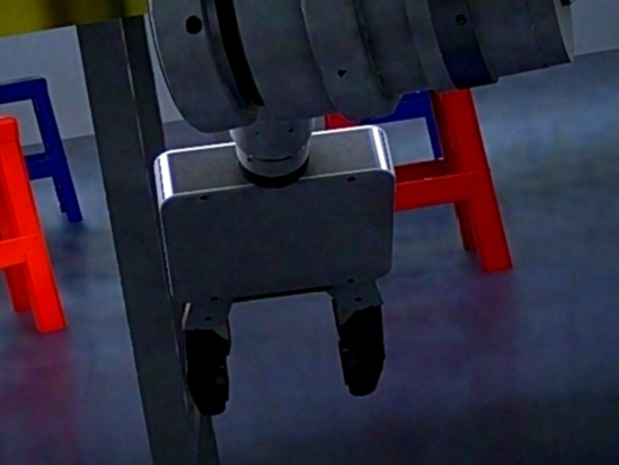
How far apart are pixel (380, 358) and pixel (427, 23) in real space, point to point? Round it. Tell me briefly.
Taking depth into account, pixel (380, 358) and pixel (427, 23) are 0.7 meters apart.

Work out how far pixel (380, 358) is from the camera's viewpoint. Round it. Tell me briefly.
Relative to the camera, pixel (380, 358) sits at a depth of 1.4 meters.

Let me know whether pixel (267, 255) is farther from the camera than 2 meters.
nope

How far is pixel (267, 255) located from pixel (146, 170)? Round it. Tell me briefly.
In the real scene, pixel (267, 255) and pixel (146, 170) are separated by 0.4 meters, point to point.

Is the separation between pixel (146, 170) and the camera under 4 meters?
yep

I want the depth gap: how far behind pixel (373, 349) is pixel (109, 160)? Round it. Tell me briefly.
The difference in camera distance, pixel (109, 160) minus pixel (373, 349), is 0.3 meters.

